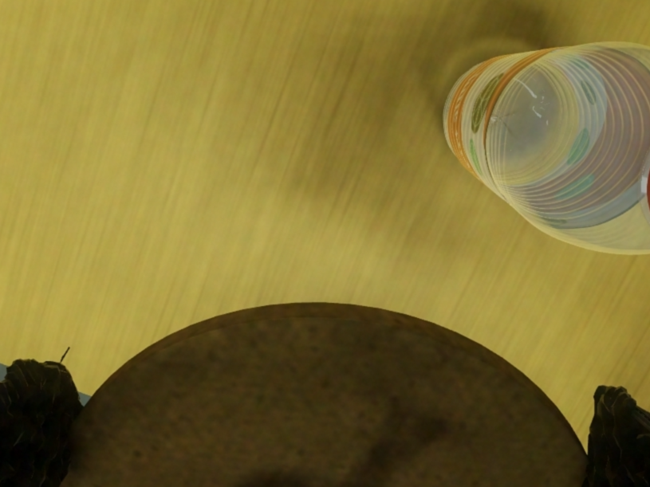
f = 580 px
the clear bottle at pixel (596, 121) depth estimate: 135 mm
camera depth of the spot at (200, 445): 99 mm
the spot at (171, 420) range from camera: 97 mm
camera range to the spot at (155, 422): 97 mm
